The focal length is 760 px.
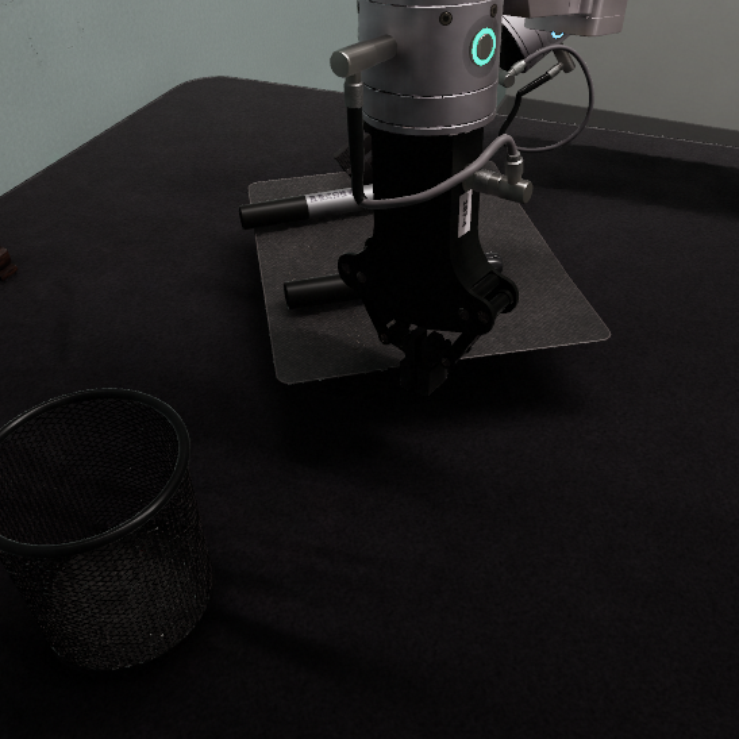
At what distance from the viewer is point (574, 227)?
0.63 metres

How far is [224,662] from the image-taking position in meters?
0.35

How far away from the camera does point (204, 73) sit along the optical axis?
944 mm

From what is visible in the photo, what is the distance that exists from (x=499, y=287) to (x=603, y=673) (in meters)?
0.18

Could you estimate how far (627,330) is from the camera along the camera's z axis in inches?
20.70

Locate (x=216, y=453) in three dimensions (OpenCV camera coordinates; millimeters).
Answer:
(-89, 49, 450)

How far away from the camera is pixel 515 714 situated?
333mm

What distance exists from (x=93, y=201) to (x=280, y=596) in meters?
0.45

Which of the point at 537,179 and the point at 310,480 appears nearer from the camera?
the point at 310,480

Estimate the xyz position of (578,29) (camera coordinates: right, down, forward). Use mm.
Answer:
(106, -173, 381)

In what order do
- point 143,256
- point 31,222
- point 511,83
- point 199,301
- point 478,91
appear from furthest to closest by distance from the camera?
point 31,222 → point 143,256 → point 199,301 → point 511,83 → point 478,91

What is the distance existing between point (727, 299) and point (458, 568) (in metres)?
0.31

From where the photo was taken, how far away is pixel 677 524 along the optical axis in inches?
15.88

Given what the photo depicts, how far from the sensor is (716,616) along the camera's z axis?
14.32 inches

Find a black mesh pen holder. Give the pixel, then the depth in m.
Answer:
(97,597), 0.373 m

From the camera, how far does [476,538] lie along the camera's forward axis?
0.40 meters

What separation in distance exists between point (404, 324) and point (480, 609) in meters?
0.15

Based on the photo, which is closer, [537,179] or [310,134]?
[537,179]

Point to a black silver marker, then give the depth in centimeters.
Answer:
[303, 291], 45.0 centimeters
